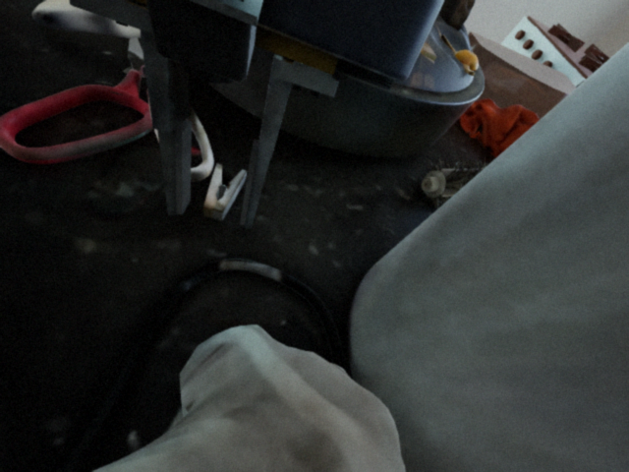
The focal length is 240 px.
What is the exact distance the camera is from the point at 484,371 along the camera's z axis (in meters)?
0.07

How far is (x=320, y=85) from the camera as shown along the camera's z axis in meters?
0.10

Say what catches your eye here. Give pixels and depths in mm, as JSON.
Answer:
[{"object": "clothes peg", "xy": [222, 191], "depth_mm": 164}, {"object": "black cord", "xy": [102, 400], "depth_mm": 98}, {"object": "dark grey bristle brush", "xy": [452, 176], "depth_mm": 226}]

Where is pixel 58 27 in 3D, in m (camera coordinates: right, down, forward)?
(-0.198, -0.161, 0.189)

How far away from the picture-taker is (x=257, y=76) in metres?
0.17

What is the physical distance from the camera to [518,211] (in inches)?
2.55

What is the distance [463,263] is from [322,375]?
0.06 metres

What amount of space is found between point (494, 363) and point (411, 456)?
0.08 m

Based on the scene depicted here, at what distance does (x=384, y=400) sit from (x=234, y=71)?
5.61 inches

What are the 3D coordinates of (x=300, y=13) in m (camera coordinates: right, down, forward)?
(-0.005, -0.076, 0.084)

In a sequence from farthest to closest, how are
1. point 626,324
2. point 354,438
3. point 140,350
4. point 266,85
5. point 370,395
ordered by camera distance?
point 266,85
point 140,350
point 370,395
point 354,438
point 626,324

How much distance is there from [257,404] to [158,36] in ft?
0.32

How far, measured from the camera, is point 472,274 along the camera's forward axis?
0.07 meters

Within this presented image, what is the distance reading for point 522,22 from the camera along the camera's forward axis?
1.22 m

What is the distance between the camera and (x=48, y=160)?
0.14 m

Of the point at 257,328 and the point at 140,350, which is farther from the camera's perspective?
the point at 140,350

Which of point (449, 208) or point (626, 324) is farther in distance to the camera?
point (449, 208)

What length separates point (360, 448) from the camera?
0.204 feet
